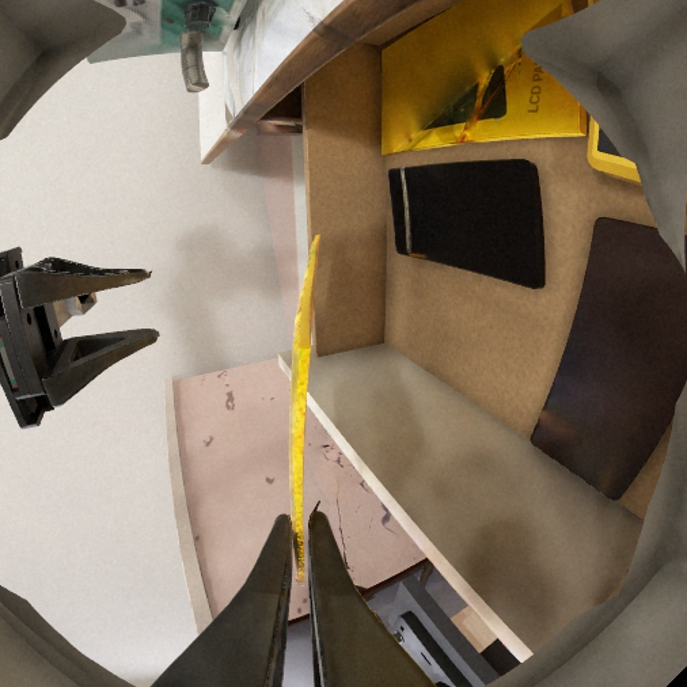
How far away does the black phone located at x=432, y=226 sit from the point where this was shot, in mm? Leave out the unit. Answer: 250
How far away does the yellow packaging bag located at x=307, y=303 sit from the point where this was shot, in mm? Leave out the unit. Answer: 84
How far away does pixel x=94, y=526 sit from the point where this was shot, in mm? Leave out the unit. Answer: 739
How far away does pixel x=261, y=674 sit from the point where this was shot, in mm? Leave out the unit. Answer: 35
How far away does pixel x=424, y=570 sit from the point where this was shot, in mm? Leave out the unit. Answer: 349
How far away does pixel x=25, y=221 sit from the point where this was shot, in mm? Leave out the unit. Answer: 443
